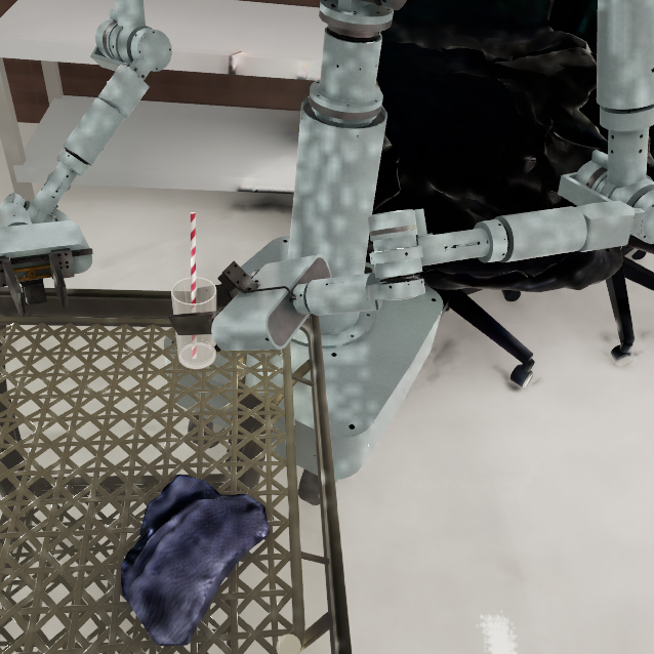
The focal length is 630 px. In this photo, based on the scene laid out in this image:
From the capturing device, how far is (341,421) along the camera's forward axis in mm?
1264

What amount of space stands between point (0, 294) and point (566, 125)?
136.4 cm

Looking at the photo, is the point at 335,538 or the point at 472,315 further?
the point at 472,315

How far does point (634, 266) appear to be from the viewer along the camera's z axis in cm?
212.9

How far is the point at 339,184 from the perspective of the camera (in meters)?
1.18

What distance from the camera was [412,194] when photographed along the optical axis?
1.79m

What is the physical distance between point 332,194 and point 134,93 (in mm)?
387

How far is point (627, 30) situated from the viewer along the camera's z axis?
2.143 feet

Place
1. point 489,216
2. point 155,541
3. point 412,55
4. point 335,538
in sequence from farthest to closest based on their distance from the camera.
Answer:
point 489,216 → point 412,55 → point 335,538 → point 155,541

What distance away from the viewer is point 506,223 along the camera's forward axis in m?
0.70

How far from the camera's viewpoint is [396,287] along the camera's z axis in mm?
660

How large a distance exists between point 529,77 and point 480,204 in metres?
0.37

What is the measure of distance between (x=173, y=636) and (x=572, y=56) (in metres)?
1.72

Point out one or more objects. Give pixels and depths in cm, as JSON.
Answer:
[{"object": "clear drinking glass", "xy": [202, 293], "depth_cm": 86.3}, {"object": "dark blue crumpled cloth", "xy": [177, 544], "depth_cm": 69.8}]

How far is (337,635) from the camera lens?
0.68 m

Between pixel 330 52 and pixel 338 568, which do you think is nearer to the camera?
pixel 338 568

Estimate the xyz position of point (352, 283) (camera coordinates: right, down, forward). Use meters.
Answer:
(0.028, -0.048, 0.697)

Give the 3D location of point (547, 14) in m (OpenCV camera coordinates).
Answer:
(0.671, -0.947, 1.865)
